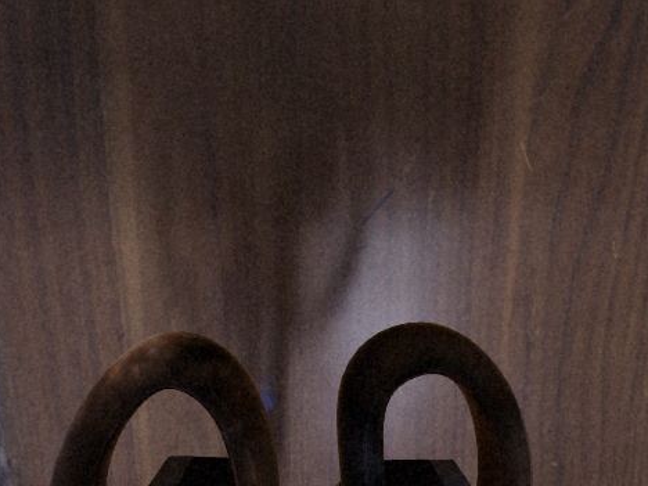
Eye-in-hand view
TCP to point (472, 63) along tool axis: 0.075 m.
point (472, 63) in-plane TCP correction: Right: 0.069 m; up: 0.129 m.
